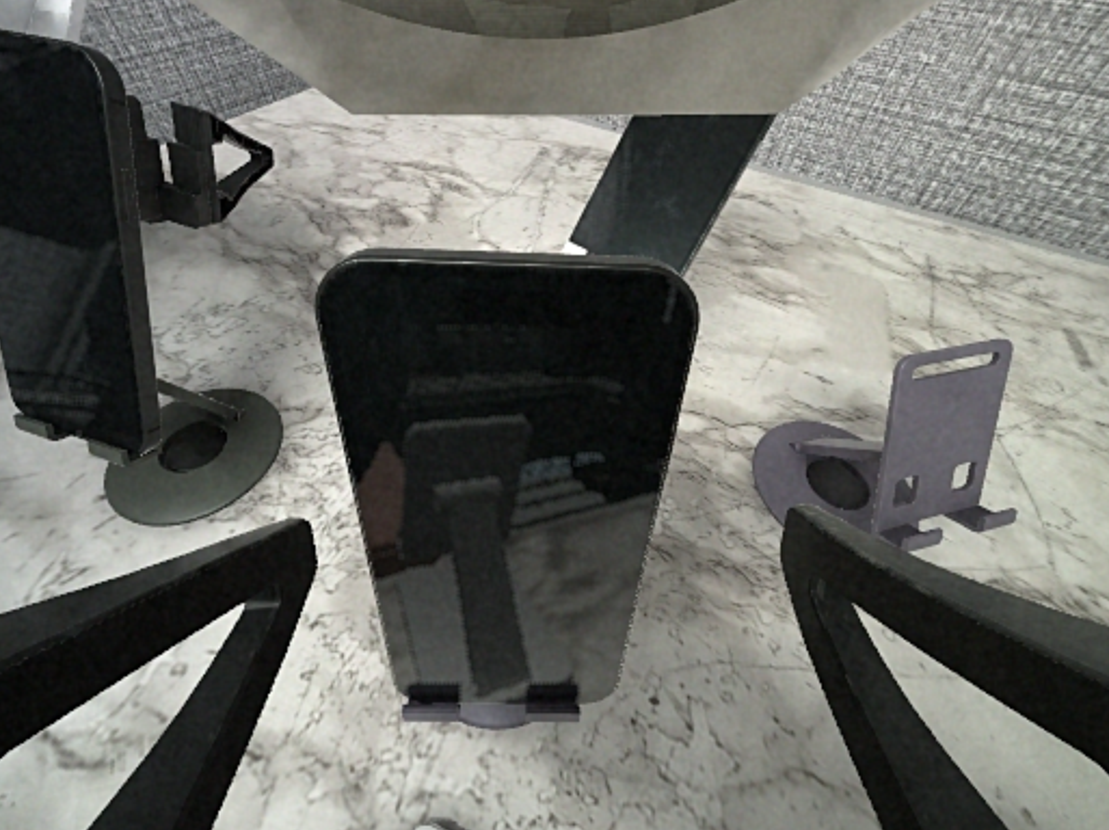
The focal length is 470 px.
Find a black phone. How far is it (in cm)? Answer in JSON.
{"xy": [68, 206], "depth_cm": 16.1}
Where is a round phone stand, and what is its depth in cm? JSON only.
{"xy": [202, 474], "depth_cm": 24.1}
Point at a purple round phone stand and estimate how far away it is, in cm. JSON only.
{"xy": [939, 418], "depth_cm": 19.0}
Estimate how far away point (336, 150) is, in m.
0.49
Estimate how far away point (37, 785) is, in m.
0.17
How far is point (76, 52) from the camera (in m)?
0.14
